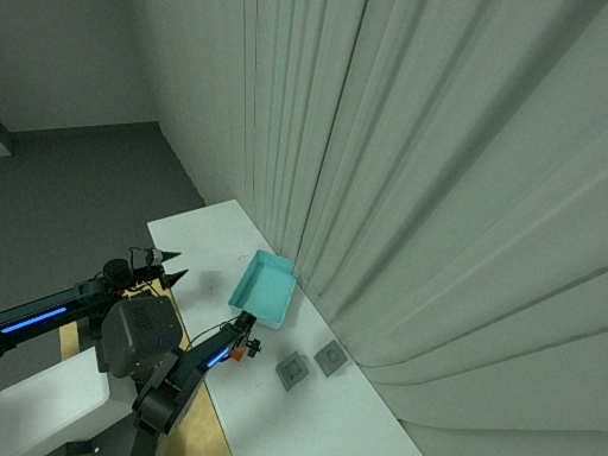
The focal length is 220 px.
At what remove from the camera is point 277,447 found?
718mm

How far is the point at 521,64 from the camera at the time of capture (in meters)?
0.30

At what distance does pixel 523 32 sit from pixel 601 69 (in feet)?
0.33

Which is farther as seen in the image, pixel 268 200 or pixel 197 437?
pixel 268 200

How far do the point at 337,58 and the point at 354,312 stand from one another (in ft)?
2.63

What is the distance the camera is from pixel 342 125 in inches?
22.85

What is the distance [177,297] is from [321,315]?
26.38 inches

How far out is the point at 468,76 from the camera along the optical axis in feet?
1.15

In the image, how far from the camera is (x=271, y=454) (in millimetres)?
704

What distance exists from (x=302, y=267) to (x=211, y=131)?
111.1cm

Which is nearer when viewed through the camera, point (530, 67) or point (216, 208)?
point (530, 67)

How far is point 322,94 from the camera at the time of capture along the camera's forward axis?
1.972ft

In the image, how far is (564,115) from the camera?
0.29 m

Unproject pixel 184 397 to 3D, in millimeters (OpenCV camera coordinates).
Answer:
(-221, 313, 400)

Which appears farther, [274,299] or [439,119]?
[274,299]

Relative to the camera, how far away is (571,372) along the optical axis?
369 mm

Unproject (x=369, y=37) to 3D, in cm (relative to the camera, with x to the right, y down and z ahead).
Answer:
(13.7, -39.8, 45.1)
